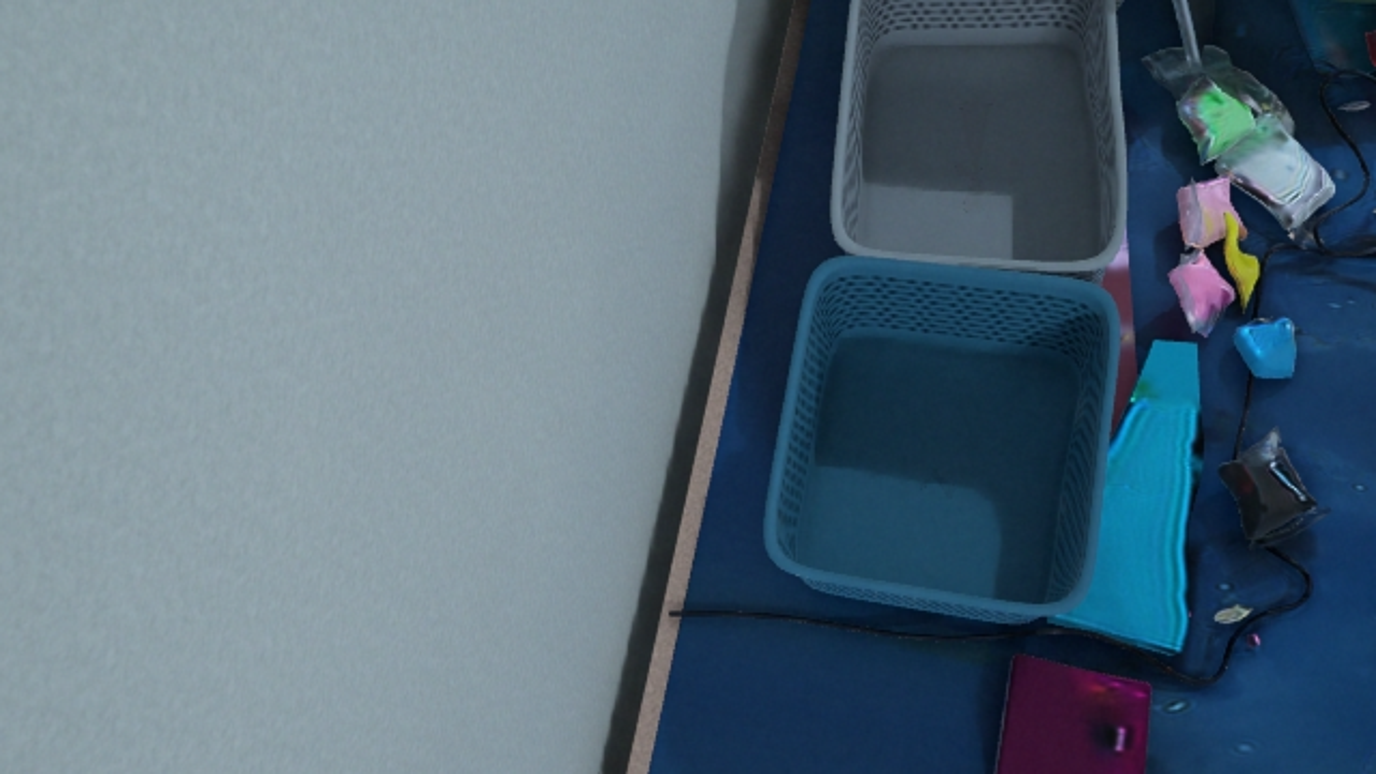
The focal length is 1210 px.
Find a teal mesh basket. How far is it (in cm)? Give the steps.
Location: (981, 478)
Endpoints: (921, 610), (964, 266)
Span in pixels = √((964 - 921)² + (610 - 266)²) = 347 px
Actual span ≈ 22.4 cm
Distance = focal length · actual span / span in pixels = 1210 · 22.4 / 347 = 78.1 cm
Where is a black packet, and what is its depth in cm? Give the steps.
Location: (1260, 471)
Endpoints: (1241, 453), (1294, 535)
Span in pixels = √((1294 - 1241)² + (535 - 453)²) = 98 px
Actual span ≈ 6.1 cm
Distance = focal length · actual span / span in pixels = 1210 · 6.1 / 98 = 75.3 cm
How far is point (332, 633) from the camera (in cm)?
43.8
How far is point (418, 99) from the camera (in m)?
0.443
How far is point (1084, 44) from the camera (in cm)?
92.7
